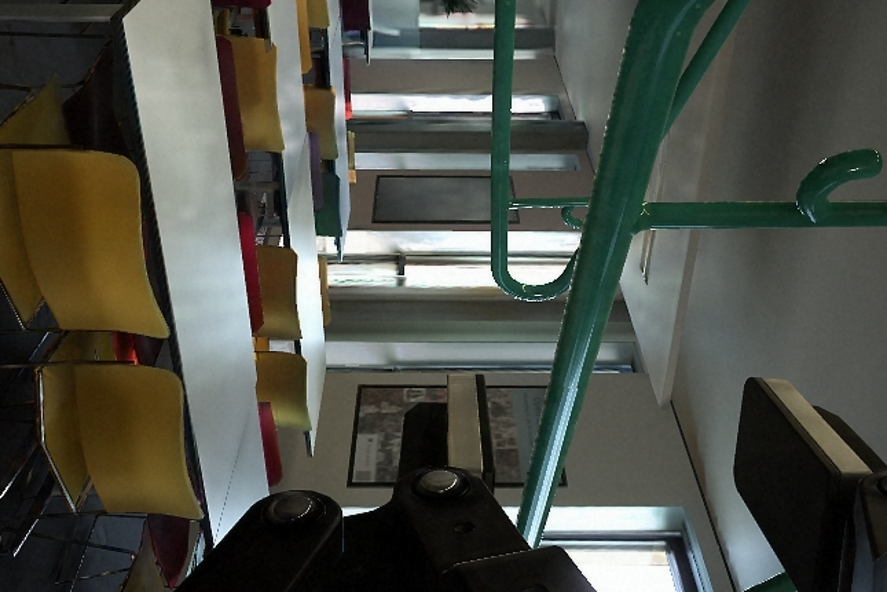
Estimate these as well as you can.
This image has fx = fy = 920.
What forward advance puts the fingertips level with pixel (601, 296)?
0.011 metres

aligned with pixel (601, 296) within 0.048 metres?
yes

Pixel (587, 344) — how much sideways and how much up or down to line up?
left 0.000 metres / up 0.006 metres

